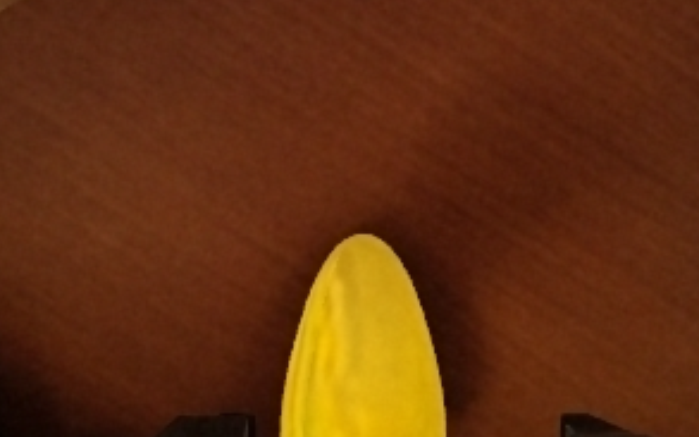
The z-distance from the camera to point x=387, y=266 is 241 millimetres.
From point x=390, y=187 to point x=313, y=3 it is 37 millimetres.
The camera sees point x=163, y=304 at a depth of 263 millimetres.
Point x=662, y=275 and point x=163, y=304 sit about 96 millimetres from each other.
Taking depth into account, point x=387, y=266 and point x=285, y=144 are 30 millimetres apart.
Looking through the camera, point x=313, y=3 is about 239 millimetres away.
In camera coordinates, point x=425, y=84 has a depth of 242 millimetres.
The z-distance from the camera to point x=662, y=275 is 251 millimetres.
